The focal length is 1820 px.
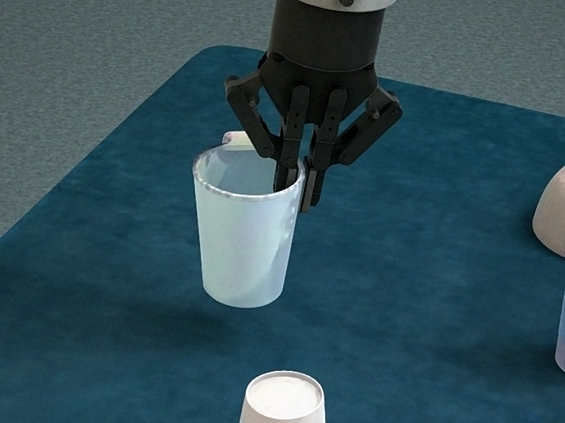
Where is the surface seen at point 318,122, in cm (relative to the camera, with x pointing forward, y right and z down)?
(128.2, 2.5, -6.3)

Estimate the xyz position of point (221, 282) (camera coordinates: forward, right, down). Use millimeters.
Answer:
(1324, -45, 52)

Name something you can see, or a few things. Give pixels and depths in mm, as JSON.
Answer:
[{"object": "tall cup-shaped container", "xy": [235, 213], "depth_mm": 1280}]

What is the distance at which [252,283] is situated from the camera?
1319 millimetres

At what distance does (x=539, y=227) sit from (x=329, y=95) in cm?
33.0

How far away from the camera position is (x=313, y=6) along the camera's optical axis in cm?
121.2

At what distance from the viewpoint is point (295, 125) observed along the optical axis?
4.191ft

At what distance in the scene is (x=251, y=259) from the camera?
1305 millimetres

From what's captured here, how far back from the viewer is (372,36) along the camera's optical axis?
123.5 cm

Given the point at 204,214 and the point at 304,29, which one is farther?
the point at 204,214

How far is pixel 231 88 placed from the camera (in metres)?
1.26

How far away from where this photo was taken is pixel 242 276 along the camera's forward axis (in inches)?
51.76

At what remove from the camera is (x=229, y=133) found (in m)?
1.35

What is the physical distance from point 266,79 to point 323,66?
0.162 feet

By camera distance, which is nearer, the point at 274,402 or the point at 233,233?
the point at 274,402

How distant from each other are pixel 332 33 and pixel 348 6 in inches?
1.27

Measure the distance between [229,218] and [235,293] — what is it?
68 mm

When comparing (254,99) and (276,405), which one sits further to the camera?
(254,99)
